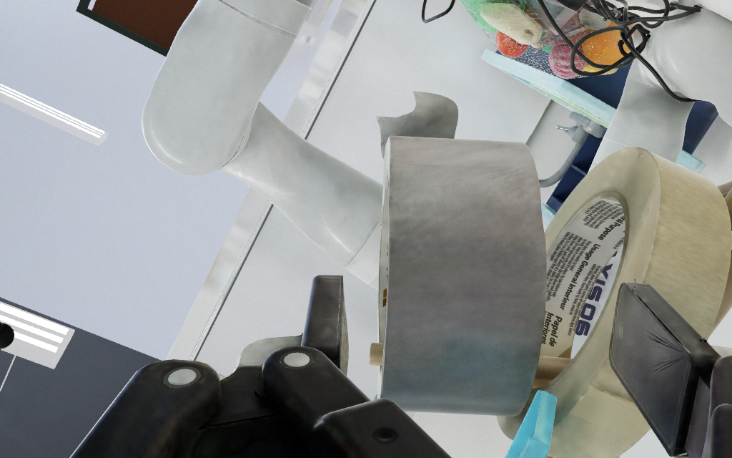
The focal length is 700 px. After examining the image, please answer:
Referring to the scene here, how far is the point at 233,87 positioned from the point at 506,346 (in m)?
0.460

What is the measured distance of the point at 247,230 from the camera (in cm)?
154.1

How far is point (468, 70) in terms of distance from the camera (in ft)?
4.841

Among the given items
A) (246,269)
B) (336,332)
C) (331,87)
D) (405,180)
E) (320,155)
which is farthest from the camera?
(246,269)

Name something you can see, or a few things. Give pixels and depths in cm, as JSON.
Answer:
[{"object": "blue clamp", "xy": [527, 435], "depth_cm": 22.8}, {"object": "grey tape roll", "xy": [429, 303], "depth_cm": 21.6}]

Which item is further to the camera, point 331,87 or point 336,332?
point 331,87

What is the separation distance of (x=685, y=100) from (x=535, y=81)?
1.552ft

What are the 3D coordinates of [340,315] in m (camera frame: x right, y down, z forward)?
(-0.005, 0.017, 0.141)

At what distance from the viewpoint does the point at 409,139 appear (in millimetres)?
249

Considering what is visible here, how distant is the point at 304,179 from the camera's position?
2.282 ft

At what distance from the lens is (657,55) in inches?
24.44

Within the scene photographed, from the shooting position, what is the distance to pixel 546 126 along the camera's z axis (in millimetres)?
1517

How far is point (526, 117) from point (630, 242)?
1331 mm

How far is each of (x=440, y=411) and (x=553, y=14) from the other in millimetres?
704

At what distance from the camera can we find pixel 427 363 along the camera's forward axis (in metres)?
0.223

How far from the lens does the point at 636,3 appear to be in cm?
73.2

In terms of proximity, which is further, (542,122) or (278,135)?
(542,122)

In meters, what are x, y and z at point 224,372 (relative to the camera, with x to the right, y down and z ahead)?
(-0.327, 0.332, 1.629)
